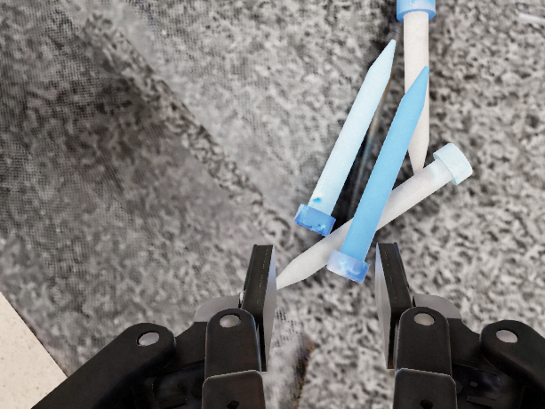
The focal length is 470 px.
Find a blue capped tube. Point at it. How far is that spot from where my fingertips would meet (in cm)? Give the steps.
Where the fingertips would meet: pixel (325, 267), depth ≈ 16.3 cm
Blue capped tube: pixel (376, 196), depth ≈ 25.2 cm
Forward = object depth - fingertip depth = 25.2 - 16.3 = 8.9 cm
Right of the fingertips ≈ 2.8 cm
Down from the fingertips ≈ -2.4 cm
Total distance = √(forward² + right² + down²) = √(8.9² + 2.8² + (-2.4)²) = 9.6 cm
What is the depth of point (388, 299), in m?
0.128
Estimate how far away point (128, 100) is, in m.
0.289
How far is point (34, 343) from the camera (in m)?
1.244
